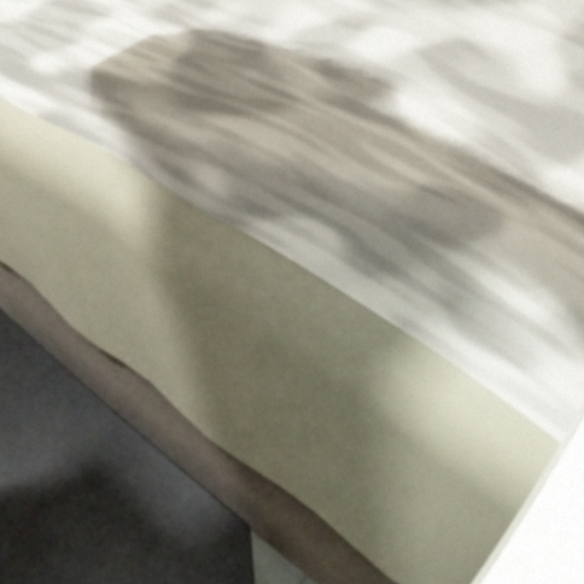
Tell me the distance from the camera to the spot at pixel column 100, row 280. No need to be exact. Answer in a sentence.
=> The camera is 0.49 m from the spot at pixel column 100, row 280.
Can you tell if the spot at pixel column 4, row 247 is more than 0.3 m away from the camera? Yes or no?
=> Yes
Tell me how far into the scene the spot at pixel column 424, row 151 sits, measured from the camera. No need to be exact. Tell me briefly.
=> 0.41 m, roughly.
